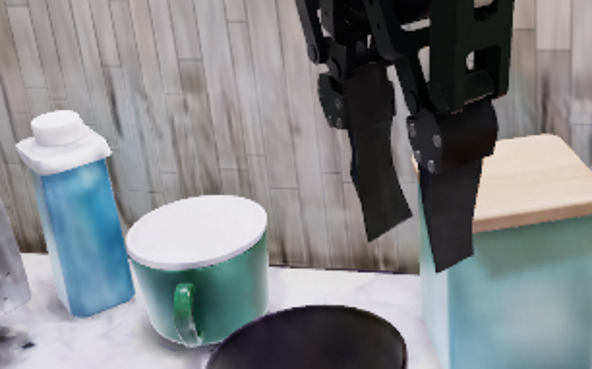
- How far back from the lens is the blue bottle at (84, 255)? Tell me briefly.
- 795 millimetres or so.
- Which of these is closer to the viewer: the canister at (505, 298) or point (190, 145)? Tell me briefly.
- The canister at (505, 298), I think.
- From this vantage point, how far off is point (591, 58)? Tell me briefly.
- Looks like 688 millimetres.
- Could you estimate how far point (136, 368) is from the camera? Tell me briefly.
- Depth: 741 millimetres.
- Ranking point (562, 300) and point (397, 53) by distance from the camera, which comes out farther? Tell me briefly.
- Farther: point (562, 300)
- Could you estimate how far point (29, 159) is from the camera? Tell me briefly.
- Around 761 millimetres.
- Let me know the depth of point (345, 240). Tell me briefly.
- Around 828 millimetres.
